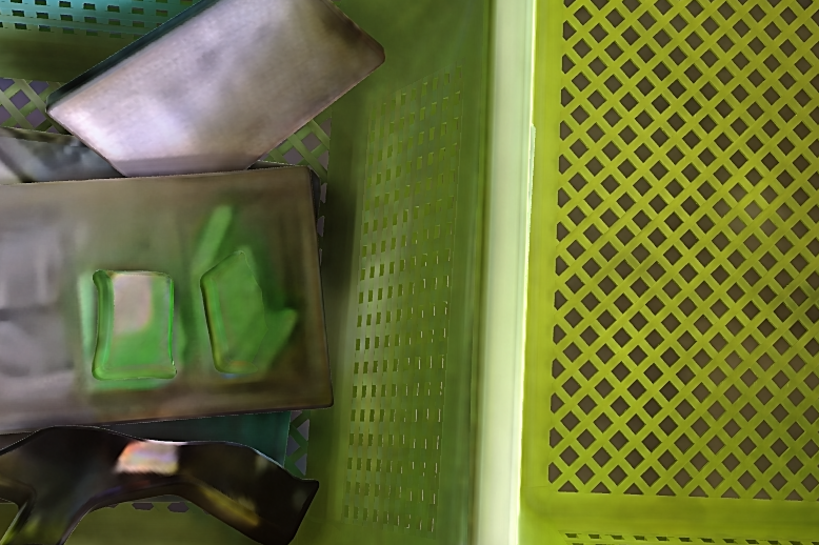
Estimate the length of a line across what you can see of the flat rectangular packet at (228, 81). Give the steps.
Physical size ≈ 11.3 cm
Edge pixels: (103, 159), (341, 11)
Size in the image = √((341 - 103)² + (159 - 11)²) = 280 px
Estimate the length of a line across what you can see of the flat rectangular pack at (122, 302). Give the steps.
Physical size ≈ 9.6 cm
Edge pixels: (112, 178), (132, 423)
Size in the image = √((132 - 112)² + (423 - 178)²) = 246 px
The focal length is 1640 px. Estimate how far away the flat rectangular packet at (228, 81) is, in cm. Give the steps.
Distance from the camera = focal length × physical size / size in the image = 1640 × 11.3 / 280 = 66.2 cm
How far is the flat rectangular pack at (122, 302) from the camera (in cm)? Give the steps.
Distance from the camera = focal length × physical size / size in the image = 1640 × 9.6 / 246 = 64.0 cm
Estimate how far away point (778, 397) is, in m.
0.68
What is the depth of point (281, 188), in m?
0.65
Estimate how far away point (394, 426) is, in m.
0.60
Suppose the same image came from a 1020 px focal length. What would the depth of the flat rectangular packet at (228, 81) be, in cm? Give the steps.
Distance from the camera = focal length × physical size / size in the image = 1020 × 11.3 / 280 = 41.2 cm
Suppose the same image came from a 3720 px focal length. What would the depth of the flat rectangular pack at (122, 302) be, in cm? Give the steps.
Distance from the camera = focal length × physical size / size in the image = 3720 × 9.6 / 246 = 145.2 cm
